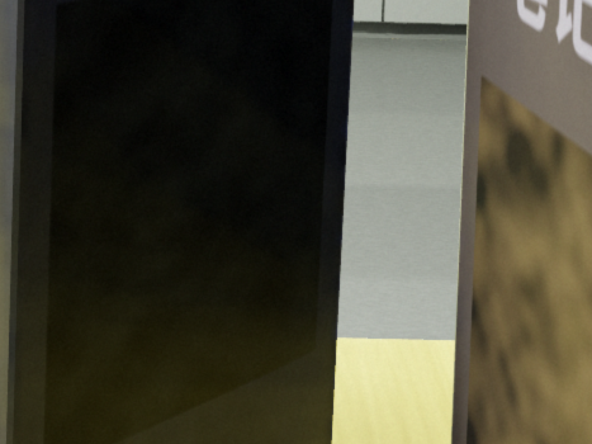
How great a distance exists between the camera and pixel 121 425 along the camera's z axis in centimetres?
75.4

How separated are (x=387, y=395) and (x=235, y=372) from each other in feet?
0.660

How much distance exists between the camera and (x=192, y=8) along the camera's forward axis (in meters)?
0.754

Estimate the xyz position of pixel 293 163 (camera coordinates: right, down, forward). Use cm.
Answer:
(-0.1, -1.7, 81.5)

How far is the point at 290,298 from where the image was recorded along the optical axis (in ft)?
2.709

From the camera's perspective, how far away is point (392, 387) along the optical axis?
1007 mm

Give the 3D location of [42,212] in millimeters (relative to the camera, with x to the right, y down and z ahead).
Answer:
(-62, -2, 707)

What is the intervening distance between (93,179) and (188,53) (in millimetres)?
51

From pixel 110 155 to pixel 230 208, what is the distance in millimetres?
65

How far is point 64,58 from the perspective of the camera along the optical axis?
0.705m

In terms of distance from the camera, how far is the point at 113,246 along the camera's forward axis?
738 millimetres

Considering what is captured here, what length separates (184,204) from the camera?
766 mm

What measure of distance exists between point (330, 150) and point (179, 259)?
83mm

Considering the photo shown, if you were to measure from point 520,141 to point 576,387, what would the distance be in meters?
0.063

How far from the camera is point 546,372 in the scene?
62.5cm

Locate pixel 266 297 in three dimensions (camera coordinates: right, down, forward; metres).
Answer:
(-0.008, 0.021, 0.813)

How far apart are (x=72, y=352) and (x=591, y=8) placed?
0.196 metres

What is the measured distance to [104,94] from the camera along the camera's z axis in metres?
0.724
